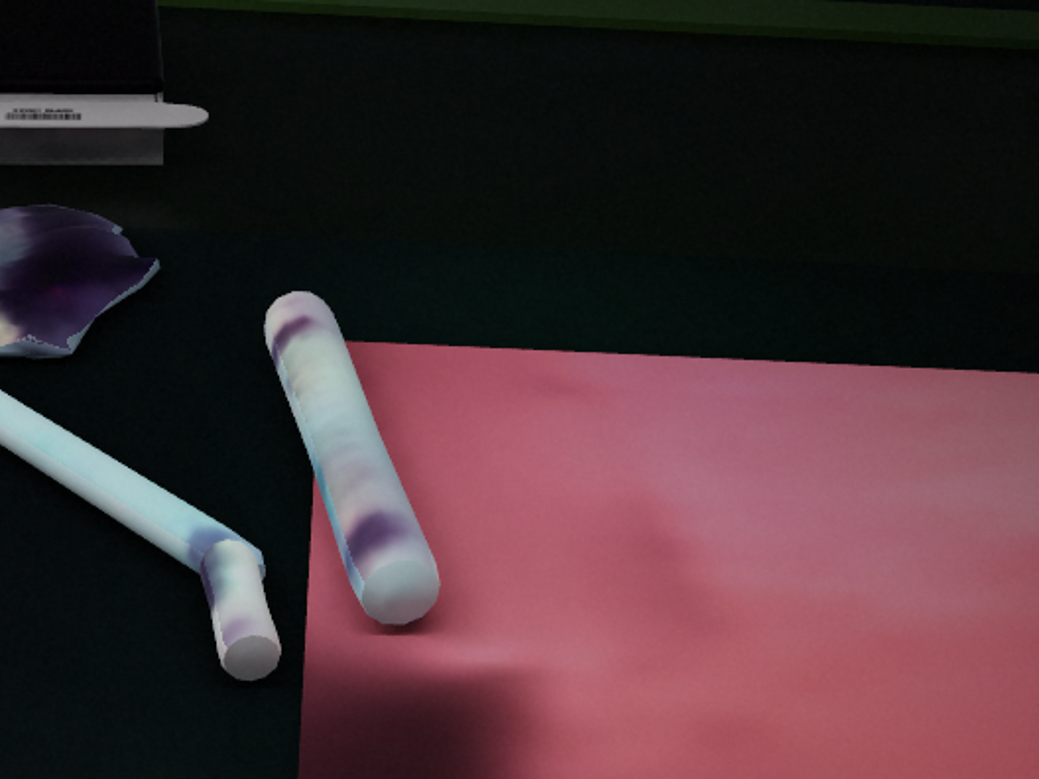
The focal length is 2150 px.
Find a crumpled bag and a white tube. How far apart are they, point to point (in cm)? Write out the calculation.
Crumpled bag: at (28, 282), depth ~ 95.5 cm
White tube: at (410, 579), depth ~ 75.5 cm
Difference across the image ~ 19.7 cm
Depth difference = 95.5 - 75.5 = 20.0 cm
Total distance = sqrt(difference across the image**2 + depth difference**2) = sqrt(19.7**2 + 20.0**2) = 28.1 cm
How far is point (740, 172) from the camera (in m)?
1.128
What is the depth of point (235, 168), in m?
1.108
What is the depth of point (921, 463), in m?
0.881
